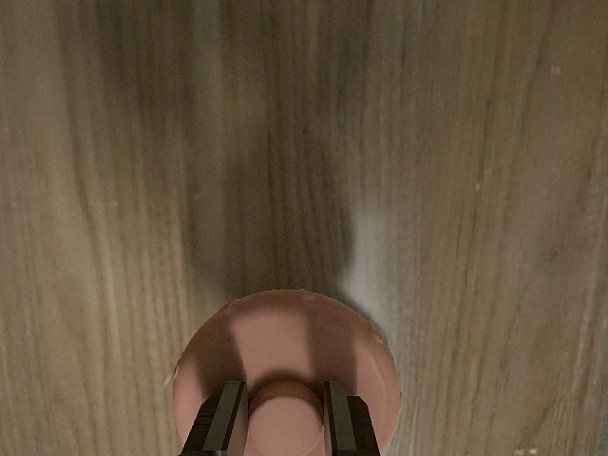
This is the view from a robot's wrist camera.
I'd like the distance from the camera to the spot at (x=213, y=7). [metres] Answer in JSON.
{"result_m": 0.195}
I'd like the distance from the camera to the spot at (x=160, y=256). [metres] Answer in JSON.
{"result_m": 0.217}
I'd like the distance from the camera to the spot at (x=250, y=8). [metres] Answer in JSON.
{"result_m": 0.196}
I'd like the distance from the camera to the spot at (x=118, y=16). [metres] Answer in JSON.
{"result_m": 0.195}
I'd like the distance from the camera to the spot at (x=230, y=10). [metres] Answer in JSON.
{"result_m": 0.196}
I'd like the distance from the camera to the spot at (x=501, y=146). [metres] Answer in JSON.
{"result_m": 0.211}
